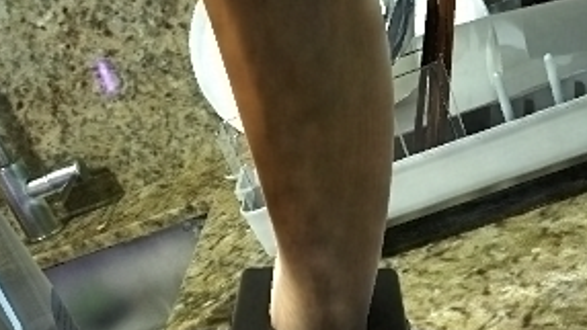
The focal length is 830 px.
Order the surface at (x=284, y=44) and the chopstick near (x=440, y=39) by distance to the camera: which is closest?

The surface at (x=284, y=44), by the look of it.

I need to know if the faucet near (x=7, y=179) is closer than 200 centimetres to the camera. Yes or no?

yes

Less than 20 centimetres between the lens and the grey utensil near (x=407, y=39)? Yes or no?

no

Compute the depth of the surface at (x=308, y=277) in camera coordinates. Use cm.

I'd estimate 11.5 centimetres.

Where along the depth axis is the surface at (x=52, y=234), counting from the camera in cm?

The surface at (x=52, y=234) sits about 109.3 centimetres away.

